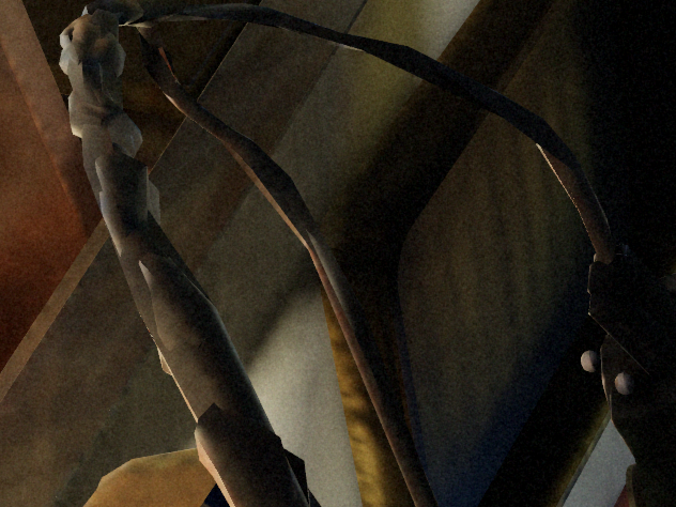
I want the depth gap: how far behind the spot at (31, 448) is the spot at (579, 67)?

301 mm.

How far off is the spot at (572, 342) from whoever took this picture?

1085 mm.

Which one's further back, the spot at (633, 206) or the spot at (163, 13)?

The spot at (633, 206).

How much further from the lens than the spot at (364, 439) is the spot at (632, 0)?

159 mm.

